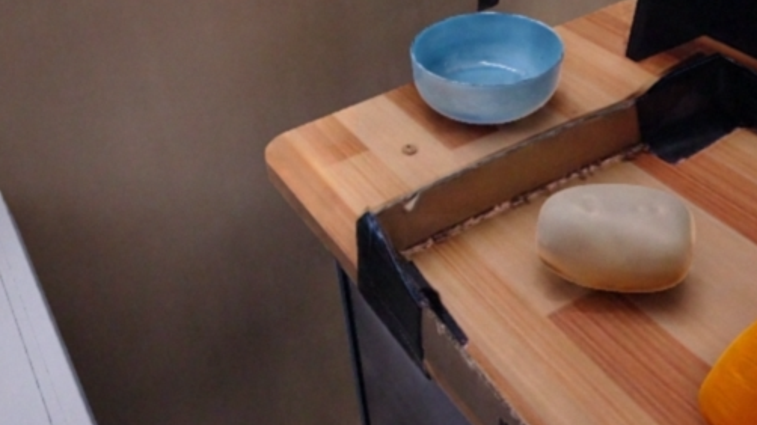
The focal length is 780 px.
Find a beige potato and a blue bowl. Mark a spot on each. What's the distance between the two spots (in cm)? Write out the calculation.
Beige potato: pixel (578, 234), depth ≈ 27.1 cm
Blue bowl: pixel (486, 47), depth ≈ 41.3 cm
Difference across the image ≈ 10.0 cm
Depth difference = 41.3 - 27.1 = 14.2 cm
Total distance = sqrt(difference across the image^2 + depth difference^2) = sqrt(10.0^2 + 14.2^2) = 17.4 cm
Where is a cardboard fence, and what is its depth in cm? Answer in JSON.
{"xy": [711, 82], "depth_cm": 36.0}
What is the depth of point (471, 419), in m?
0.269
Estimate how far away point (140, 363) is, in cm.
54.7
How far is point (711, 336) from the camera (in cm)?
27.1
